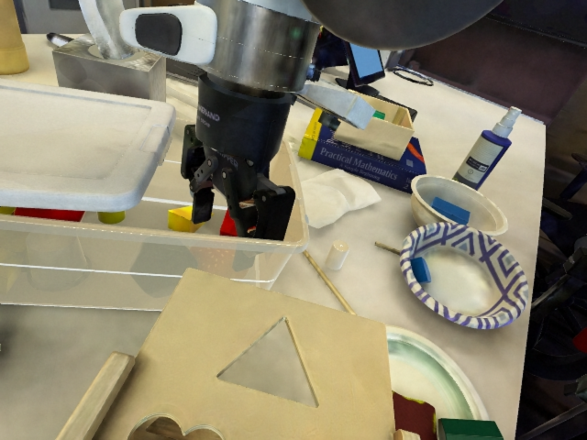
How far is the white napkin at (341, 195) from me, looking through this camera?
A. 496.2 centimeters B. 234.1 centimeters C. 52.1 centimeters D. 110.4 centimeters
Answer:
C.
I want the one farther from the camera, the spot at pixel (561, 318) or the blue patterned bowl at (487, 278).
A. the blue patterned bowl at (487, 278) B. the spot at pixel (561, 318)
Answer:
B.
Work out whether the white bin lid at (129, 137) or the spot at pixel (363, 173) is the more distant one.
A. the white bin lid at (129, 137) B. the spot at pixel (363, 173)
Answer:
B.
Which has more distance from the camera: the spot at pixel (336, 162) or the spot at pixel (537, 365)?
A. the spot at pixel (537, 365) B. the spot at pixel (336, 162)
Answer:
A.
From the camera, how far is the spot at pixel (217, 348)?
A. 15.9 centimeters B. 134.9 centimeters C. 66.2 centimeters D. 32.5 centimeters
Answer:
A.
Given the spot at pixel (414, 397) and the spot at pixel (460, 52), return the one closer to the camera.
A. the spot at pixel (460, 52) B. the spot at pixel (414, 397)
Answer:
B.
